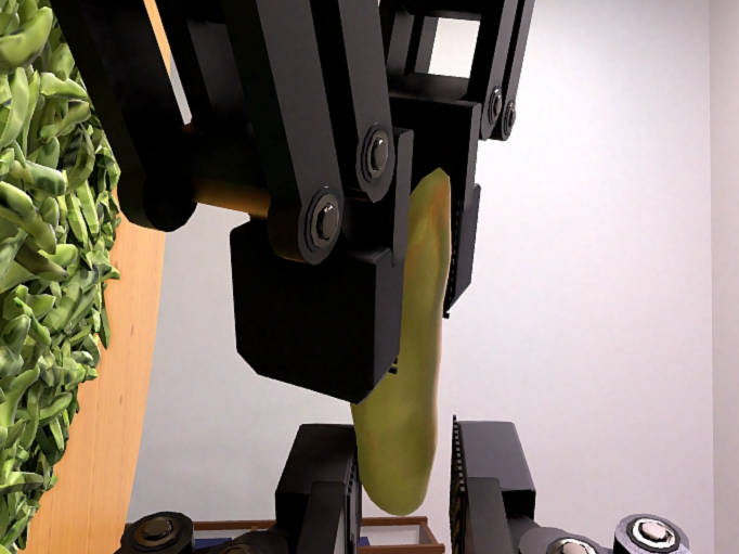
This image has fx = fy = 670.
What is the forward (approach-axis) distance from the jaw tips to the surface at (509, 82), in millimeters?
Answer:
approx. 13 mm
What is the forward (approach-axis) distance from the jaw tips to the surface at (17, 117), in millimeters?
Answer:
approx. 207 mm
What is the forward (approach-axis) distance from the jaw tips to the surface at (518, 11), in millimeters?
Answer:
approx. 15 mm
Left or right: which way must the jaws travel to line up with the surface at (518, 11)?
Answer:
right
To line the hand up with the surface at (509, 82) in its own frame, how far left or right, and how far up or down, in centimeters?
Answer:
right 1.5 cm, up 5.5 cm
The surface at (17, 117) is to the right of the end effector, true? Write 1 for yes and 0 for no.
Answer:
0
